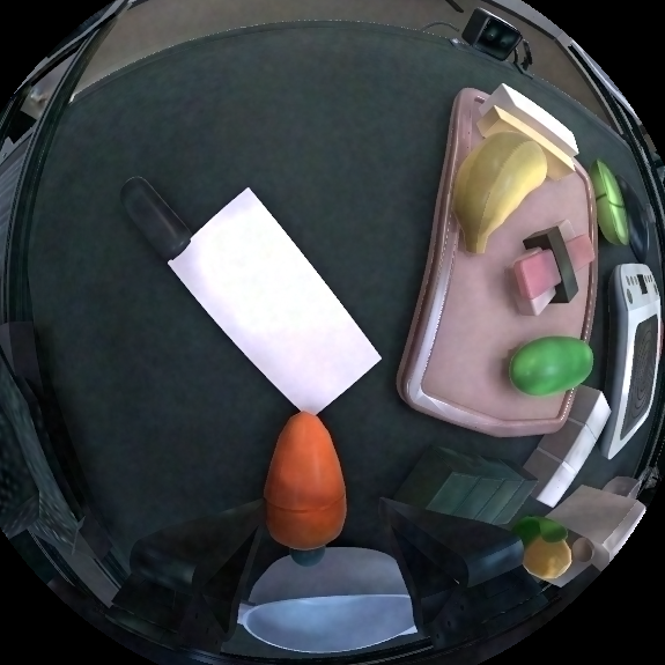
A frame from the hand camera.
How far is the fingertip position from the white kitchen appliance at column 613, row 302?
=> The white kitchen appliance is 0.267 meters away.
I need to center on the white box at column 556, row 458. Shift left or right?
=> Right, judging by the image.
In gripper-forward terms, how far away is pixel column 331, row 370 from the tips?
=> About 0.021 meters, forward only.
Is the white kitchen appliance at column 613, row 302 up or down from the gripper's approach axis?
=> For pointing at the white kitchen appliance at column 613, row 302, the required vertical shift in the gripper frame is up.
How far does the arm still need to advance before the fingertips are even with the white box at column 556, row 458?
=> Something like 0.008 meters.
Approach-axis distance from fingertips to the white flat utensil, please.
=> Around 0.016 meters forward.
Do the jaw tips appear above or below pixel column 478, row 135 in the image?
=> The jaw tips appear below pixel column 478, row 135 in the image.
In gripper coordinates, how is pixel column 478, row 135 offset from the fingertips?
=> Pixel column 478, row 135 is 0.098 meters right, 0.201 meters up and 0.020 meters forward.
